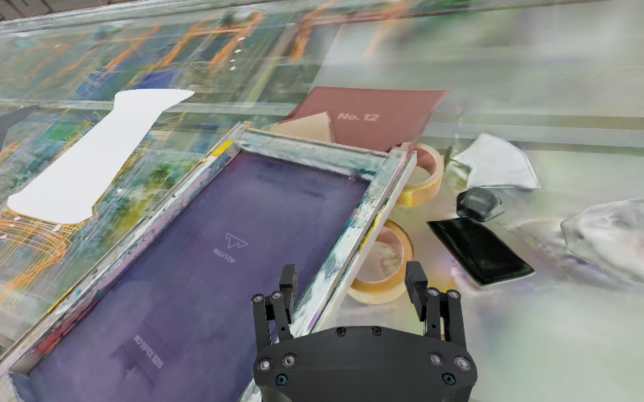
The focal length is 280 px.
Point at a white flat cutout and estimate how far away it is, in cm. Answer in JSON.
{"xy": [76, 171], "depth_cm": 69.8}
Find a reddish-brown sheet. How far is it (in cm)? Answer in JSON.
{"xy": [373, 108], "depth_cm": 59.5}
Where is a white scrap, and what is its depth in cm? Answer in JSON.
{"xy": [498, 168], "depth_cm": 44.9}
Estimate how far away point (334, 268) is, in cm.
33.0
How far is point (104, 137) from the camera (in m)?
0.761
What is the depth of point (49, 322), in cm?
40.9
